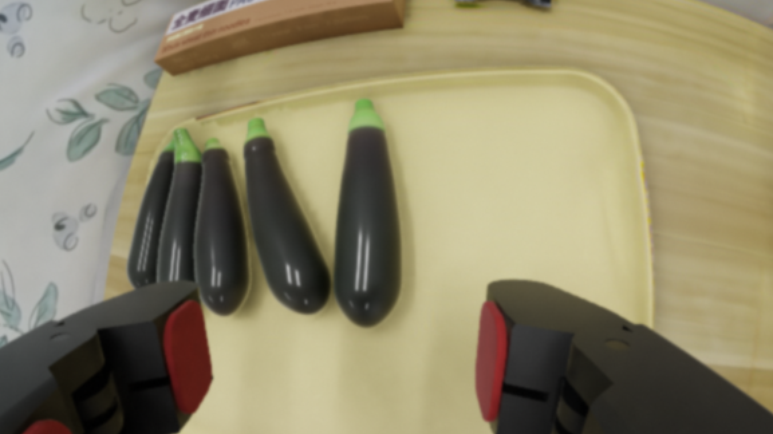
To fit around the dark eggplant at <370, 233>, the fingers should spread 3.9 cm.
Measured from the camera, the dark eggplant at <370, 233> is 21.8 cm away.
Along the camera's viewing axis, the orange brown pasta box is 29.3 cm out.
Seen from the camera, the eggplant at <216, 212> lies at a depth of 26.1 cm.
